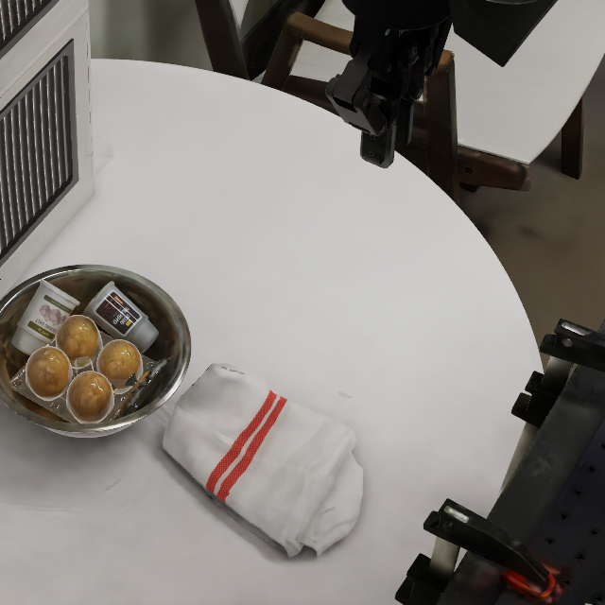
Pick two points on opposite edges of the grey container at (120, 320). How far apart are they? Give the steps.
True size ≈ 7.3 cm
Edge pixels: (95, 295), (147, 348)
Size in pixels = √((147 - 95)² + (348 - 295)²) = 74 px
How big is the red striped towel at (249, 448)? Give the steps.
True size ≈ 20.5 cm
Edge pixels: (176, 403), (358, 515)
Size in pixels = √((358 - 176)² + (515 - 403)²) = 214 px
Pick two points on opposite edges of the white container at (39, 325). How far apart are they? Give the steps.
True size ≈ 7.1 cm
Edge pixels: (23, 352), (61, 290)
Size in pixels = √((61 - 23)² + (352 - 290)²) = 73 px
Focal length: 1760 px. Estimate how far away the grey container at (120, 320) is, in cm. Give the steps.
Depth = focal length × true size / size in pixels = 1760 × 7.3 / 74 = 173.6 cm
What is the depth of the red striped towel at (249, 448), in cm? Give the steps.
Depth = focal length × true size / size in pixels = 1760 × 20.5 / 214 = 168.6 cm
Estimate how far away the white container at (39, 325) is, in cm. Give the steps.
Depth = focal length × true size / size in pixels = 1760 × 7.1 / 73 = 171.2 cm
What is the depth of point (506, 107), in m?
2.522
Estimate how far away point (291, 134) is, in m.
1.987
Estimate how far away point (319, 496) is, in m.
1.661
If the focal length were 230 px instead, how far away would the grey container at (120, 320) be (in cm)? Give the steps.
Depth = focal length × true size / size in pixels = 230 × 7.3 / 74 = 22.7 cm
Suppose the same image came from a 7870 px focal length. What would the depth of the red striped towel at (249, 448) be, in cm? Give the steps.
Depth = focal length × true size / size in pixels = 7870 × 20.5 / 214 = 753.9 cm
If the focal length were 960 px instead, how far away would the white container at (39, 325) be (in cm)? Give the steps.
Depth = focal length × true size / size in pixels = 960 × 7.1 / 73 = 93.4 cm
